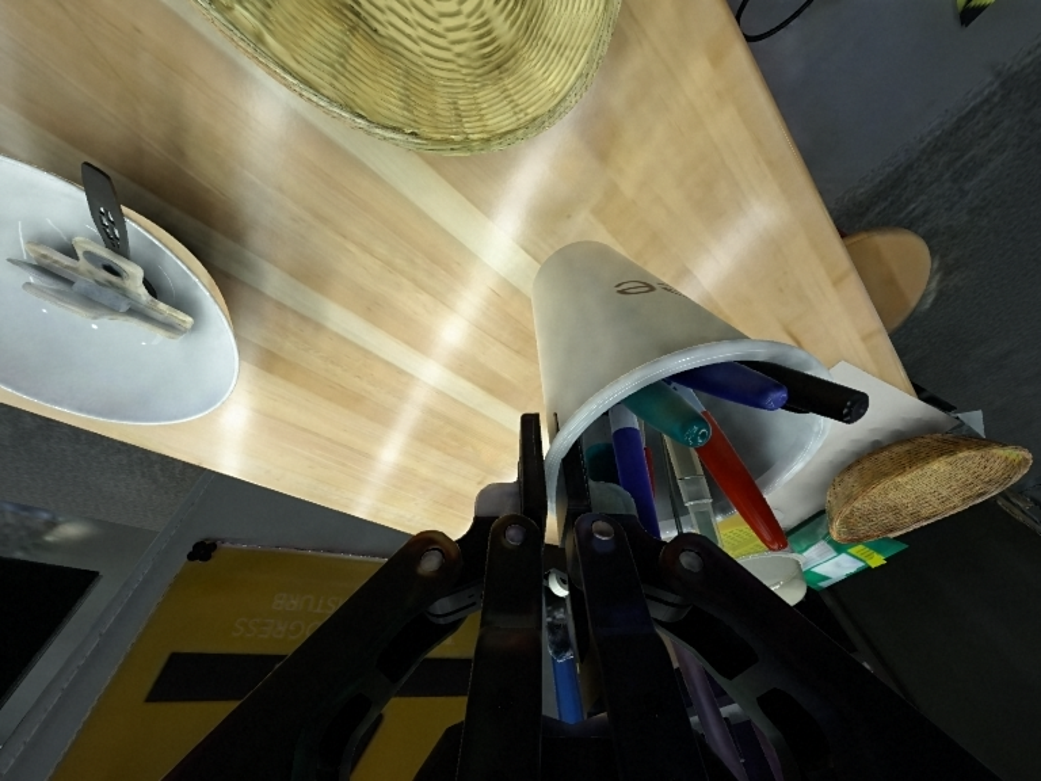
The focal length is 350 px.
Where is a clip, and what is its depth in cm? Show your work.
Pixel: (107, 275)
Opposite edges: (87, 318), (116, 253)
Size in the image = sqrt((116 - 87)^2 + (318 - 253)^2) = 71 px
Actual size: about 4.2 cm
Depth = focal length * actual size / size in the image = 350 * 4.2 / 71 = 20.7 cm
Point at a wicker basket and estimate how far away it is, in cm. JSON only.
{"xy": [929, 496], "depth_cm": 52.2}
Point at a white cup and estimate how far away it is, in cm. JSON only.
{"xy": [609, 336], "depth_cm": 11.0}
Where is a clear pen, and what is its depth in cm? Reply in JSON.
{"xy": [683, 469], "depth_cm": 13.9}
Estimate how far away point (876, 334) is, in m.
0.36
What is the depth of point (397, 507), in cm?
48.1
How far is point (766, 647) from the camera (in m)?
0.06
